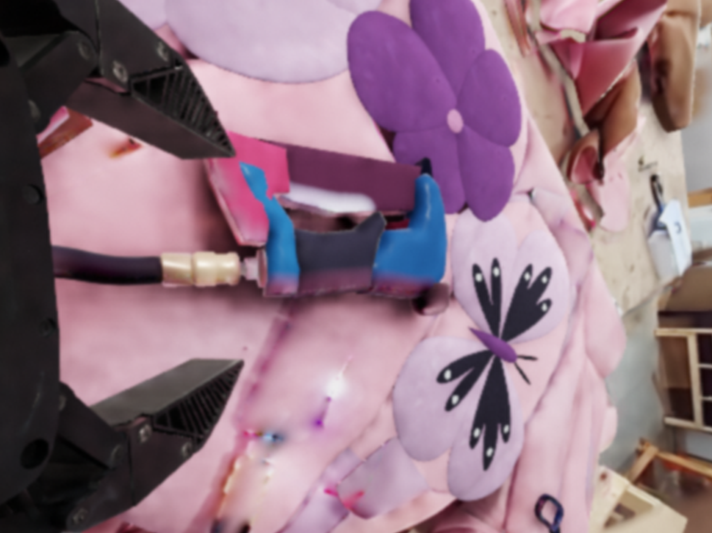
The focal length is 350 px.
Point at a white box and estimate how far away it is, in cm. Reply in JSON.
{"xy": [679, 252], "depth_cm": 96.6}
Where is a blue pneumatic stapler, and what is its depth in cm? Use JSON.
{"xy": [362, 266], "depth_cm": 27.4}
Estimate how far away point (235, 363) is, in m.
0.166
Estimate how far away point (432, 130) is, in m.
0.368
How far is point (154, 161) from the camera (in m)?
0.230
